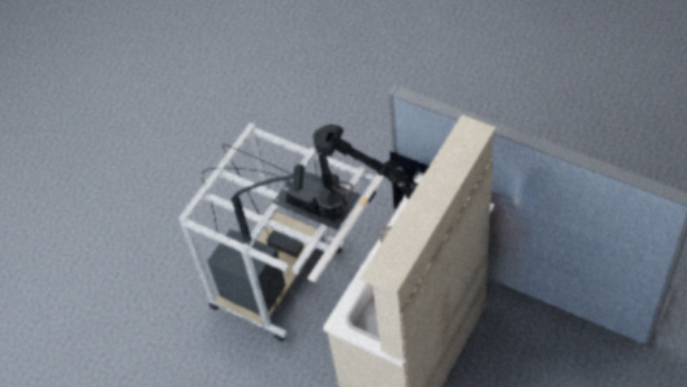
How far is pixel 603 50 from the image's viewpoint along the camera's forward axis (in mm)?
4771

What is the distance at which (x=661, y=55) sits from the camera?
15.510ft

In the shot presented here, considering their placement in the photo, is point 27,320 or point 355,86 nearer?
point 27,320

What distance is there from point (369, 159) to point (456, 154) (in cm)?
29.2

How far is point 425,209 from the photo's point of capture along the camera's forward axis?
307.2 cm

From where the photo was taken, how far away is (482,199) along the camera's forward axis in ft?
11.146

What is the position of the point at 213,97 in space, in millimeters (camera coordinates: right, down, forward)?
(-577, -428, 4806)

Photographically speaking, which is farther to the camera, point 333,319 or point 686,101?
point 686,101

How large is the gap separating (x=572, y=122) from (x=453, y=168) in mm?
1572

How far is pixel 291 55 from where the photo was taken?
491.2 cm

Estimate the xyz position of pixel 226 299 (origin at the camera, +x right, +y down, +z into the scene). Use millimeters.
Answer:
(-446, 402, 4088)

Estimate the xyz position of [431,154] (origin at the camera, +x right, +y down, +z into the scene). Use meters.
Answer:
(0.302, -0.133, 3.694)

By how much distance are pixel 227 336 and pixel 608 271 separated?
1.445m

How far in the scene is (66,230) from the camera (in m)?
4.455

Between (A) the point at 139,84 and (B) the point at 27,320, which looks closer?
(B) the point at 27,320

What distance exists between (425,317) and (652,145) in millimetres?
1652

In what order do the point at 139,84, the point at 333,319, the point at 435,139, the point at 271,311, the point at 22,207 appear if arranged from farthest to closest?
1. the point at 139,84
2. the point at 22,207
3. the point at 271,311
4. the point at 435,139
5. the point at 333,319

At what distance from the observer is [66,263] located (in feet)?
14.309

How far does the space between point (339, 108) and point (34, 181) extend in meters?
1.342

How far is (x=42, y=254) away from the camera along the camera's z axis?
4397 millimetres

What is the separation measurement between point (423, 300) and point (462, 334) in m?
0.742

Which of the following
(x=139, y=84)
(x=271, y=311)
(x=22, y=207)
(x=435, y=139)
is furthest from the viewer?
(x=139, y=84)

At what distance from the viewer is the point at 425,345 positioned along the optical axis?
3436mm
